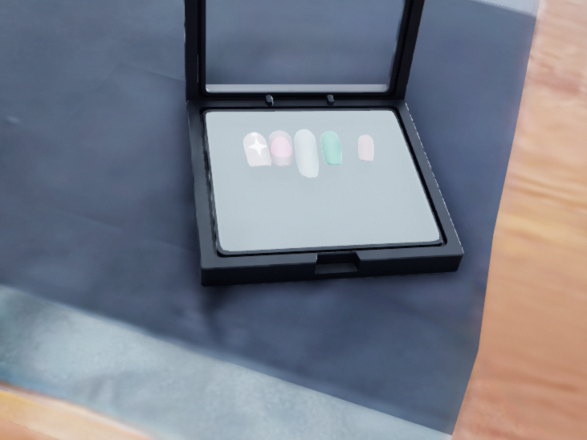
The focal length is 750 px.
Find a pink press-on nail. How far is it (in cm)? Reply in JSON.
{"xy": [279, 140], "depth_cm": 29.0}
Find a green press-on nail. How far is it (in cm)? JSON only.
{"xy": [330, 140], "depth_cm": 29.5}
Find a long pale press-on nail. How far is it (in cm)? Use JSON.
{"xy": [311, 155], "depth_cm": 28.8}
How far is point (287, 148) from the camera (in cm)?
28.9
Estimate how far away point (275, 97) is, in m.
0.312
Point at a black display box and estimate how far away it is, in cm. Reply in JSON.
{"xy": [267, 57], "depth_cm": 30.0}
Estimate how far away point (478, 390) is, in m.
0.241
